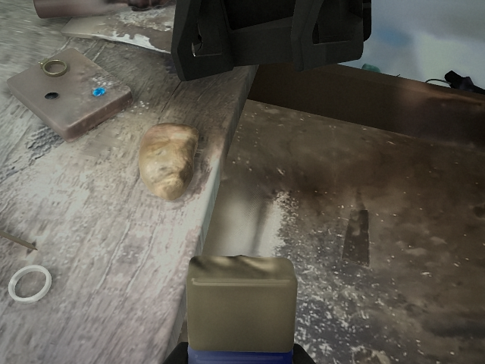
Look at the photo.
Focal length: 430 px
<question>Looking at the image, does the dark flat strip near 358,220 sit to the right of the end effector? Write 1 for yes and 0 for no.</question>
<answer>1</answer>
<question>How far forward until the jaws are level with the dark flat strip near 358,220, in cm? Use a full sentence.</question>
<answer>In the pointing direction, the distance still to close between the jaws and the dark flat strip near 358,220 is 26.7 centimeters.</answer>
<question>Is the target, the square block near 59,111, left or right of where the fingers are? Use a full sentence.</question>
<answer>Aligning the TCP with the square block near 59,111 requires a shift to the left.</answer>
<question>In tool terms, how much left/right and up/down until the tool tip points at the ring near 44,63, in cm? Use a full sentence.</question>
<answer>The planar move that aligns the end effector with the ring near 44,63 is 14.7 centimeters left and 4.8 centimeters up.</answer>
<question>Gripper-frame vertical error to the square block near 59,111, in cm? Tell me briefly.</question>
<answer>Move 1.9 centimeters up.</answer>
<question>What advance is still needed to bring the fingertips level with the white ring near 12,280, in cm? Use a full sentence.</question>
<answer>The forward offset of the white ring near 12,280 from the gripper's fingertips along the tool axis is 11.3 centimeters.</answer>
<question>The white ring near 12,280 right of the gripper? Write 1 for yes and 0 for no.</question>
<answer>0</answer>
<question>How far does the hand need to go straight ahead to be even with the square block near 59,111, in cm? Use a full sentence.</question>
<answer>The forward offset of the square block near 59,111 from the gripper's fingertips along the tool axis is 21.6 centimeters.</answer>
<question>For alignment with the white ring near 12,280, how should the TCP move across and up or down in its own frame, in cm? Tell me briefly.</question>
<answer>It's 12.1 centimeters left and 5.1 centimeters down.</answer>
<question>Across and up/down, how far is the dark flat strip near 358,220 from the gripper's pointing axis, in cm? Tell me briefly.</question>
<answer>Shift 11.0 centimeters right and 9.2 centimeters down.</answer>
